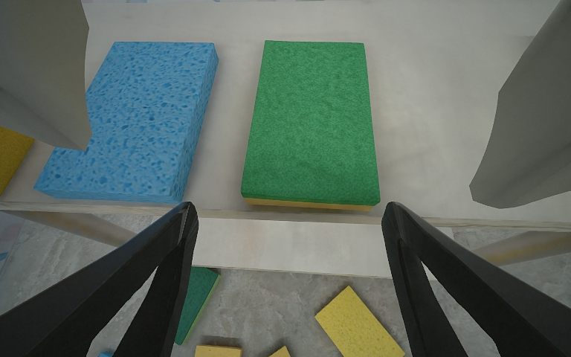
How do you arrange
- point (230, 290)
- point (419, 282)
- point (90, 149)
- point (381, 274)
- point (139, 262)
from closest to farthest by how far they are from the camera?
point (139, 262)
point (419, 282)
point (90, 149)
point (381, 274)
point (230, 290)

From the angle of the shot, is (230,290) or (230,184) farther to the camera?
(230,290)

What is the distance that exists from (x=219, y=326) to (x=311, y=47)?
1.433 feet

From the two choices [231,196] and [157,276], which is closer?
[157,276]

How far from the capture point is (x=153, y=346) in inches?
3.26

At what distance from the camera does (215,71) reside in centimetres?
19.1

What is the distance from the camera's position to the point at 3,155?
15.1 cm

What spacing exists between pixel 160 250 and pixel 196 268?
0.409 metres

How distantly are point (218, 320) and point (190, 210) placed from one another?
0.400m

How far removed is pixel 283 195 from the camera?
12.4 cm

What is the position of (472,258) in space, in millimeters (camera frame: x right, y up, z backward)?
(49, -21, -67)

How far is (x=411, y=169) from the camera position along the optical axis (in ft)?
0.489

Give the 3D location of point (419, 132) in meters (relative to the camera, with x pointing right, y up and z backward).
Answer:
(0.084, 0.029, -0.160)

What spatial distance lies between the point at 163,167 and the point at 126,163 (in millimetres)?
21

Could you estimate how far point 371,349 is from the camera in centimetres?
38.5

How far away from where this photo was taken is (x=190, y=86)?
0.165m

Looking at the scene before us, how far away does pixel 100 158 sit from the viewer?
5.61 inches
